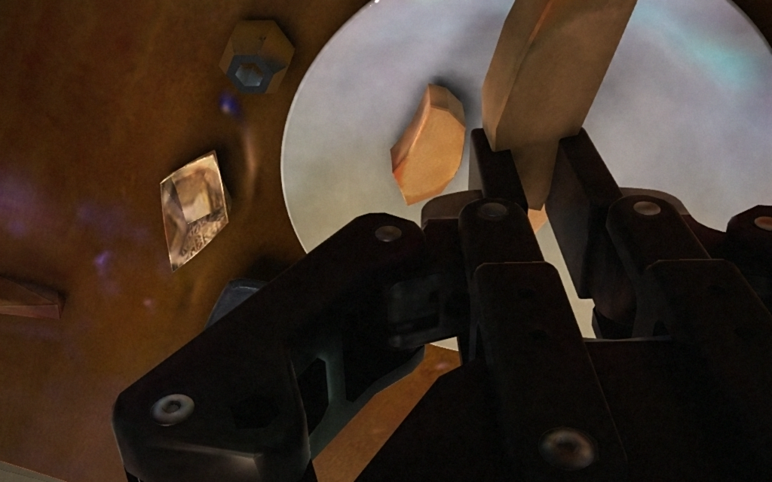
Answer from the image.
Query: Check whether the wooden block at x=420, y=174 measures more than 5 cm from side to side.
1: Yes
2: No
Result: 2: No
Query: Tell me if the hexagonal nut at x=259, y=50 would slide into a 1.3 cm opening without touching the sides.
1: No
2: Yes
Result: 1: No
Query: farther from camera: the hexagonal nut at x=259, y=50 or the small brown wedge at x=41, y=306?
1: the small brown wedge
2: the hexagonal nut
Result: 1: the small brown wedge
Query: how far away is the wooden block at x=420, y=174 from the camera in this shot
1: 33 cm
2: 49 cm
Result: 1: 33 cm
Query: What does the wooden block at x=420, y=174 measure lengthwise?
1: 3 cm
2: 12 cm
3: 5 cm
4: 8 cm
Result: 3: 5 cm
